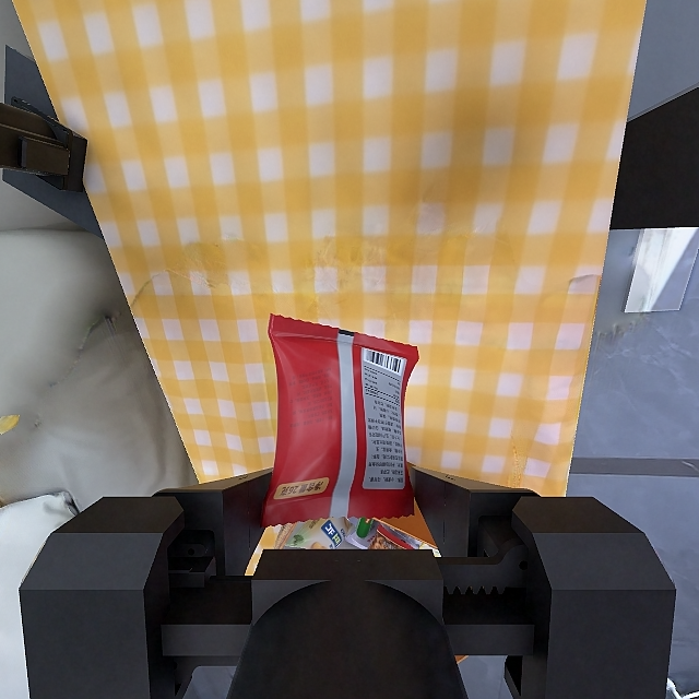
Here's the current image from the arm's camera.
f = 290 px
Question: For this image, determine the depth of the red snack bag at pixel (346, 371). A rough figure will do.
Answer: 15 centimeters.

Question: Distance of point (8, 534) from the lens? A rough figure will do.
Answer: 51 centimeters.

Question: Does the gap between the lens and point (95, 694) exceed 3.8 centimeters? Answer yes or no.
Answer: Yes.

Question: i need the depth for point (686, 178)
A rough figure will do.
Answer: 32 centimeters.

